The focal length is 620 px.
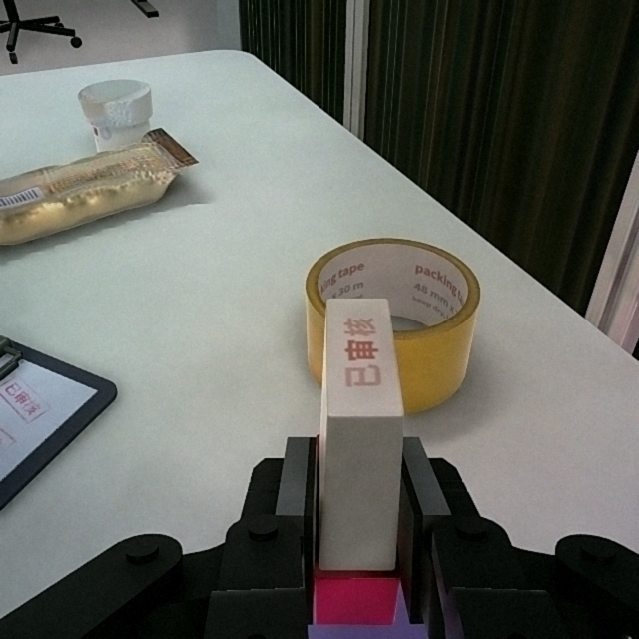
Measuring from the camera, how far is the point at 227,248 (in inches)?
16.85

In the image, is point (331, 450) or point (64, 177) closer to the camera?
point (331, 450)

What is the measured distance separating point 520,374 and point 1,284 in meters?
0.323

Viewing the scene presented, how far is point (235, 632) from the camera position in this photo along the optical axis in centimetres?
7.2

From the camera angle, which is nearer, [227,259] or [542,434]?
[542,434]

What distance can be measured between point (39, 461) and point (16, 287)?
0.513 feet

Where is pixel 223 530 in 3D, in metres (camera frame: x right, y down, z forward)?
(-0.040, 0.088, 0.257)

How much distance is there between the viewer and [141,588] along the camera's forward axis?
87 millimetres

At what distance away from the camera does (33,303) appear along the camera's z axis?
0.381 meters

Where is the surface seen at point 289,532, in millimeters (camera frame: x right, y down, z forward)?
(-5, 35, 101)

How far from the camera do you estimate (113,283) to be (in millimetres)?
397

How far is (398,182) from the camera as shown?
0.503 m

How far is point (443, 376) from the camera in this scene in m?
0.298

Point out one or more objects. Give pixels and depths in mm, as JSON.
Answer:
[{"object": "snack package", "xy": [53, 195], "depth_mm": 429}, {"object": "clipboard", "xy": [21, 473], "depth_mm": 276}]

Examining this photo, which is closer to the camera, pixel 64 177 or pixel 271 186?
pixel 64 177

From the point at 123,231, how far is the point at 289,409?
0.216 m

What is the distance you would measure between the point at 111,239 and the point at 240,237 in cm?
9.1

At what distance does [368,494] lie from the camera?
0.109 metres
